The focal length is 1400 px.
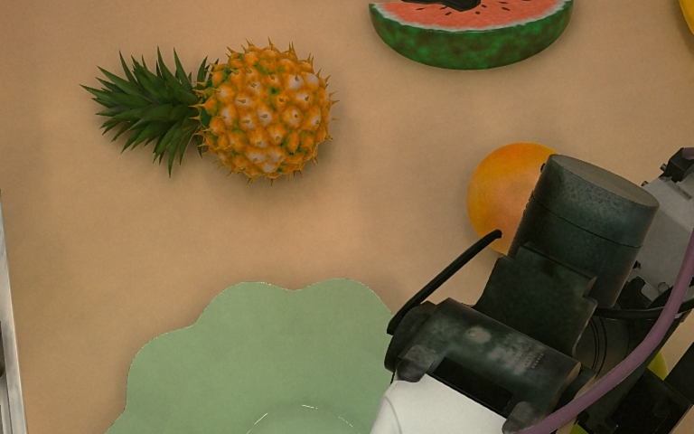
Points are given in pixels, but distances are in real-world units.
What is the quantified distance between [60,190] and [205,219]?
0.110 meters

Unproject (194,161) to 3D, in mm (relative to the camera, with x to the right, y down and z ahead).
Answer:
(-110, -40, 1018)

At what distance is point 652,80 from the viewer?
1.020m

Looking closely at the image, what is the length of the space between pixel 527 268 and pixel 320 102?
336 millimetres

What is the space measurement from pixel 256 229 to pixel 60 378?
168 millimetres

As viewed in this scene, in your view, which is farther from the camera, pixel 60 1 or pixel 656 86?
pixel 60 1

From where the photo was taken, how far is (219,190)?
1005 mm

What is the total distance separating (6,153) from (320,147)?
0.232 meters

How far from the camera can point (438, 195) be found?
3.247 feet

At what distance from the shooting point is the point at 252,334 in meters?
0.912

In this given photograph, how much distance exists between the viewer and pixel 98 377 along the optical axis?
0.946 metres

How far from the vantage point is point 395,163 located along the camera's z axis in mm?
1005

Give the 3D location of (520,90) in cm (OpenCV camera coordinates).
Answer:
(12.7, -9.2, 102.5)

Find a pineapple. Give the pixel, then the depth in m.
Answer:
(279,122), 0.942 m

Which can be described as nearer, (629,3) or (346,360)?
(346,360)

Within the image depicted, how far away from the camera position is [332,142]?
3.182 feet

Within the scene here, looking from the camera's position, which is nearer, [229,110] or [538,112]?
[229,110]

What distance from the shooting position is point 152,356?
2.923 feet
